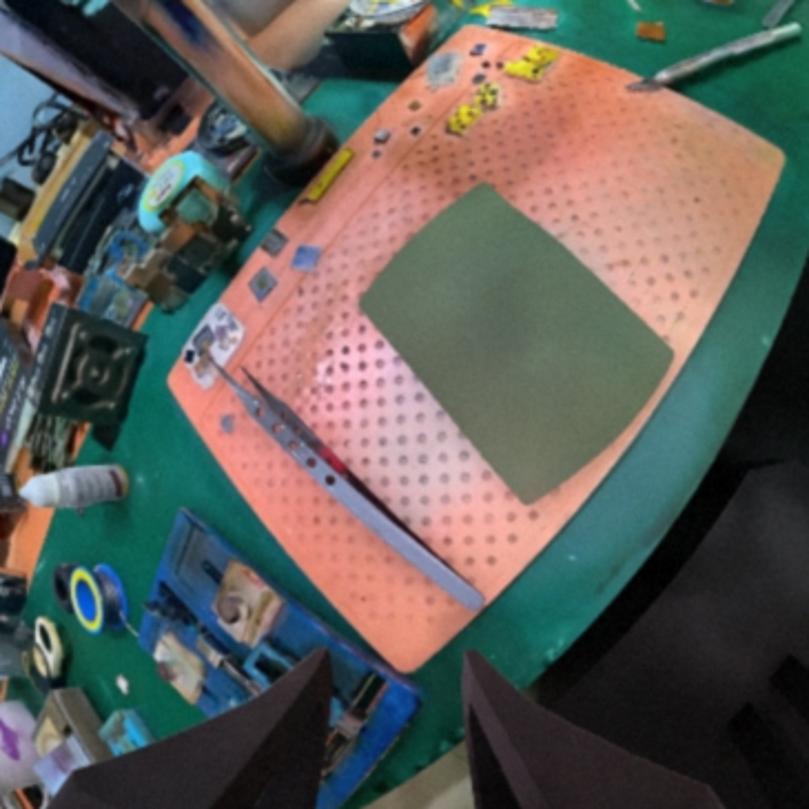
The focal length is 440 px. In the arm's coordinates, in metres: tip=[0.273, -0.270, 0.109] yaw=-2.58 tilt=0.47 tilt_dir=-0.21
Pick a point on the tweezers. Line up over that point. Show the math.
Tweezers: pixel (448, 577)
Where the gripper would land: (442, 619)
Error right in the image ≈ 0.003 m
Error up in the image ≈ 0.017 m
Image right, in the arm's axes = (cos(yaw), sin(yaw)) = (cos(-2.58), sin(-2.58)) = (-0.846, -0.533)
Image up, in the arm's axes = (-sin(yaw), cos(yaw)) = (0.533, -0.846)
Move = error right * image right + error up * image up = 0.003 * (-0.846, -0.533) + 0.017 * (0.533, -0.846) = (0.007, -0.016) m
Goal = tip + move = (0.273, -0.270) + (0.007, -0.016) = (0.280, -0.286) m
Length of the move = sqrt(0.007^2 + (-0.016)^2) = 0.017 m
Already lined up (within 0.02 m)? 0.017 < 0.02, so yes
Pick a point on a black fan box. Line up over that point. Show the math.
Black fan box: pixel (91, 366)
Where the gripper would land: (442, 619)
Error right in the image ≈ -0.175 m
Error up in the image ≈ 0.096 m
Image right, in the arm's axes = (cos(yaw), sin(yaw)) = (cos(-2.58), sin(-2.58)) = (-0.846, -0.533)
Image up, in the arm's axes = (-sin(yaw), cos(yaw)) = (0.533, -0.846)
Move = error right * image right + error up * image up = -0.175 * (-0.846, -0.533) + 0.096 * (0.533, -0.846) = (0.199, 0.012) m
Goal = tip + move = (0.273, -0.270) + (0.199, 0.012) = (0.472, -0.258) m
Length of the move = sqrt(0.199^2 + 0.012^2) = 0.199 m
Already lined up (within 0.02 m)? 0.199 >= 0.02, so no
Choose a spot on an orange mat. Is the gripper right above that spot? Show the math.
Orange mat: pixel (708, 191)
Where the gripper would land: (442, 619)
Error right in the image ≈ 0.109 m
Error up in the image ≈ 0.147 m
Image right, in the arm's axes = (cos(yaw), sin(yaw)) = (cos(-2.58), sin(-2.58)) = (-0.846, -0.533)
Image up, in the arm's axes = (-sin(yaw), cos(yaw)) = (0.533, -0.846)
Move = error right * image right + error up * image up = 0.109 * (-0.846, -0.533) + 0.147 * (0.533, -0.846) = (-0.014, -0.182) m
Goal = tip + move = (0.273, -0.270) + (-0.014, -0.182) = (0.259, -0.452) m
Length of the move = sqrt((-0.014)^2 + (-0.182)^2) = 0.183 m
Lined up (within 0.02 m)? 0.183 >= 0.02, so no
